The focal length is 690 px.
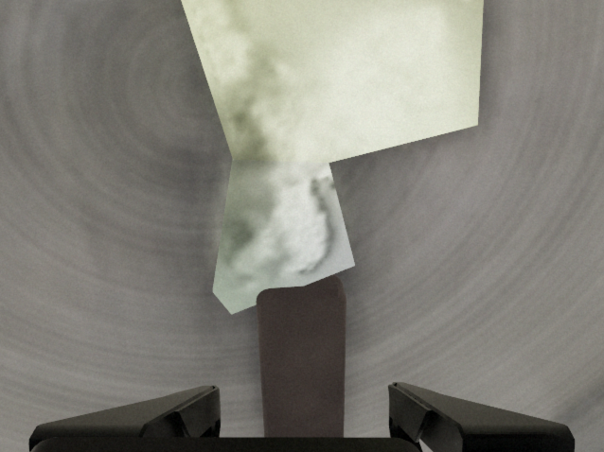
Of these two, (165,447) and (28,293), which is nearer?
(165,447)

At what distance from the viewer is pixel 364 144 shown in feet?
0.557

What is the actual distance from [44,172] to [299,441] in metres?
0.097

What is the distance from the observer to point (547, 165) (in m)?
0.186

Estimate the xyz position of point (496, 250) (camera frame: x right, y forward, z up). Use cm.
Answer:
(5.7, 20.0, -0.7)

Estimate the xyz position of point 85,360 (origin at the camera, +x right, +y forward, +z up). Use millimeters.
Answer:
(-64, 206, -40)

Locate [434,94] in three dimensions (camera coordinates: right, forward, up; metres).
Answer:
(0.032, 0.165, 0.032)

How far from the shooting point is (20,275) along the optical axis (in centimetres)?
18.8

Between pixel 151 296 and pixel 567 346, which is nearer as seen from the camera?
pixel 151 296

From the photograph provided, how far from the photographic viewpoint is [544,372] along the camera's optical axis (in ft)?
0.749

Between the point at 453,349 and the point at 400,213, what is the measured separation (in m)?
0.056

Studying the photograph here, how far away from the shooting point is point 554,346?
22.3 centimetres

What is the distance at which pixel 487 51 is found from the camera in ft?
0.551

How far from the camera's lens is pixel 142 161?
174 millimetres

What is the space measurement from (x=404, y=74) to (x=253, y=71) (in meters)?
0.036

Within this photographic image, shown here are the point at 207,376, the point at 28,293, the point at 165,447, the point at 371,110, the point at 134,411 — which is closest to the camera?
the point at 165,447

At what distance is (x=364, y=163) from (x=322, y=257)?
0.028 m

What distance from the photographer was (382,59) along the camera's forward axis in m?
0.159

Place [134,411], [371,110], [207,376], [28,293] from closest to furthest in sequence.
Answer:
[134,411]
[371,110]
[28,293]
[207,376]

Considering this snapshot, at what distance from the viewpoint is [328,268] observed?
187mm

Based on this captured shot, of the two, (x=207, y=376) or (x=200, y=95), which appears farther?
(x=207, y=376)

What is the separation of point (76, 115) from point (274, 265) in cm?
6.2
